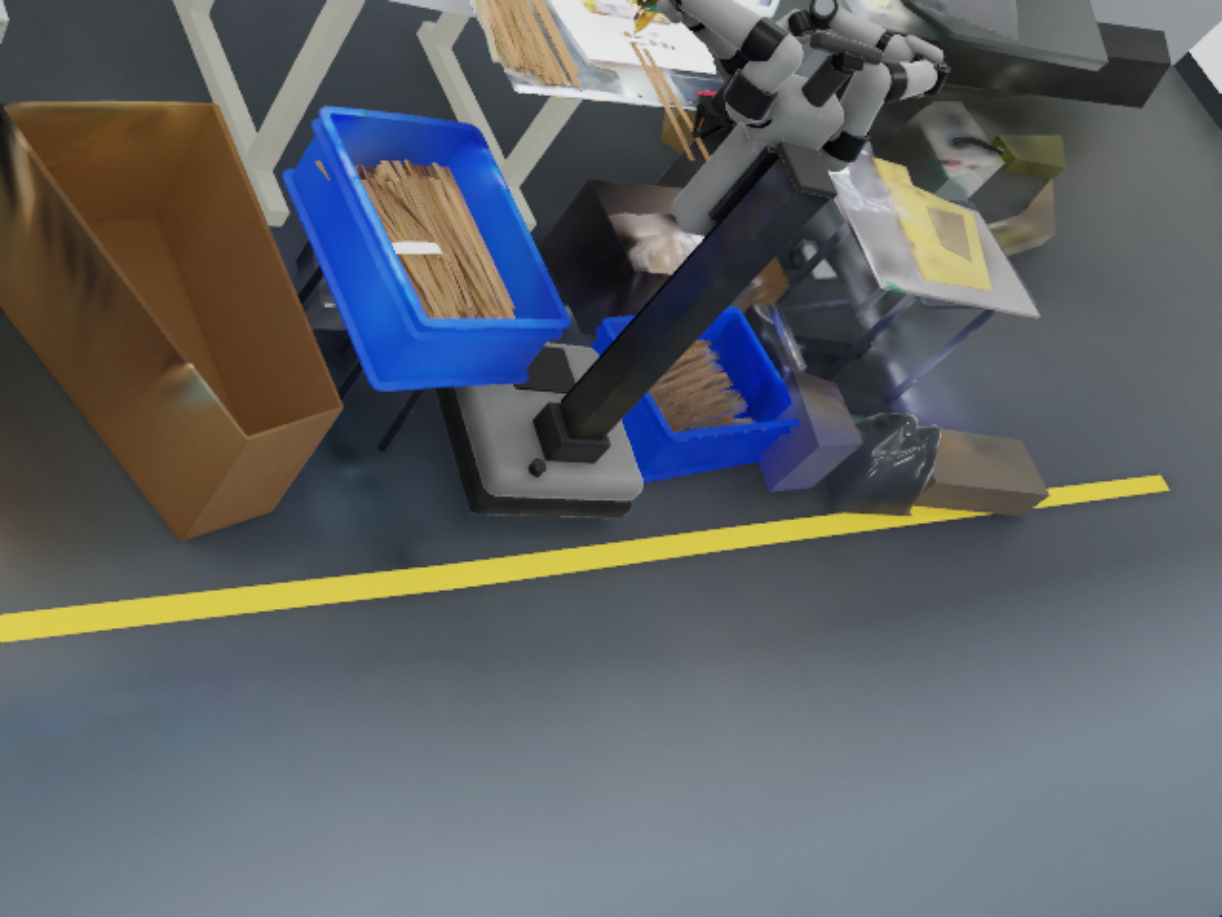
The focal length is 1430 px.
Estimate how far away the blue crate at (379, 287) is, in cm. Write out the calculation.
True span ≈ 65.3 cm
Edge pixels: (367, 111), (483, 385)
Apparent span = √((483 - 367)² + (385 - 111)²) = 298 px
Depth = focal length × true span / apparent span = 1430 × 65.3 / 298 = 313.4 cm
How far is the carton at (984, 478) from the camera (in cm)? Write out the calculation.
True span ≈ 26.5 cm
Edge pixels: (980, 511), (991, 435)
Apparent span = √((991 - 980)² + (511 - 435)²) = 77 px
Depth = focal length × true span / apparent span = 1430 × 26.5 / 77 = 492.1 cm
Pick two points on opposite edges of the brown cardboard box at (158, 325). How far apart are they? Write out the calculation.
True span ≈ 97.6 cm
Edge pixels: (66, 101), (240, 521)
Apparent span = √((240 - 66)² + (521 - 101)²) = 455 px
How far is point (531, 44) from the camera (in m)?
3.189
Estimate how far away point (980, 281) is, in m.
4.329
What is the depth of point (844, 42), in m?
2.881
